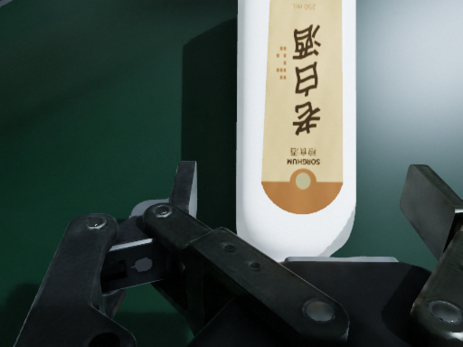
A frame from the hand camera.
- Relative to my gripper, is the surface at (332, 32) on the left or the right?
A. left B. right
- B
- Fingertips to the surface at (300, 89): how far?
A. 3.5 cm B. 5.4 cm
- A
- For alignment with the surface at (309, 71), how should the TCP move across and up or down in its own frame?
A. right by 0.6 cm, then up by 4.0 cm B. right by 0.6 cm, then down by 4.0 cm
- A
